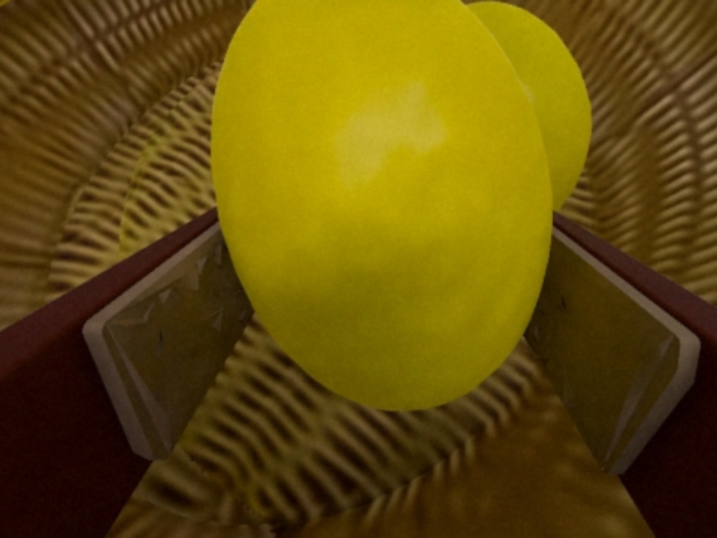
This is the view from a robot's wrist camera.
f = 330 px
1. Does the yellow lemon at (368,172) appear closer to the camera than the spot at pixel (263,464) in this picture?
Yes
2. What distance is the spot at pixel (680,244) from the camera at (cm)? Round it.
Looks like 9 cm.
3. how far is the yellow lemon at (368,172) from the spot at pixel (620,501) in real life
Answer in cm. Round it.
About 7 cm, straight-line.
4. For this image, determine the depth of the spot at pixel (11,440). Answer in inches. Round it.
About 1 in.
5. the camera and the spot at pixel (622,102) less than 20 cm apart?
Yes
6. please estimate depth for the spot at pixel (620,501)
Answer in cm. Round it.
Close to 6 cm.
